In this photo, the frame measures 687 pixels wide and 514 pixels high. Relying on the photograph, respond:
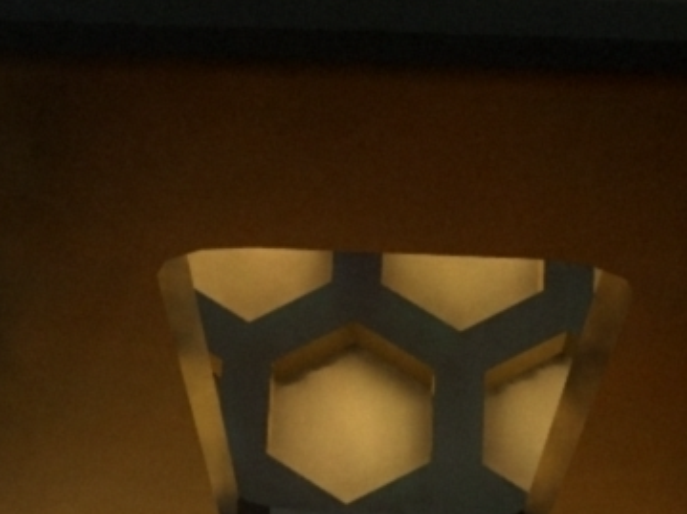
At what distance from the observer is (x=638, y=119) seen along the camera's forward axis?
0.075m

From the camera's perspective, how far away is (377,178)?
82mm

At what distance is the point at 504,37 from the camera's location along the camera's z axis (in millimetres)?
71

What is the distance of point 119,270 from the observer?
93 millimetres

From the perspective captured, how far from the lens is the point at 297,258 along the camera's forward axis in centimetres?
21.0

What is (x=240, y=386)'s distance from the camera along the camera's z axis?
0.648ft

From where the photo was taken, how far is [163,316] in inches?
3.90
